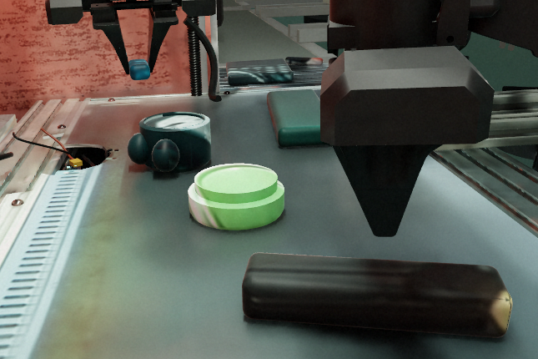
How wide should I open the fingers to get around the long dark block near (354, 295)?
About 45 millimeters.

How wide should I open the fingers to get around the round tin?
About 81 millimeters.

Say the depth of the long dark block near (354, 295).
About 334 millimeters.

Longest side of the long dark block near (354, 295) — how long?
About 151 millimeters.

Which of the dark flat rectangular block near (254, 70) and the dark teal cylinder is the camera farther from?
The dark flat rectangular block.

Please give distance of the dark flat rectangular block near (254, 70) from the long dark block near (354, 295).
About 754 millimeters.

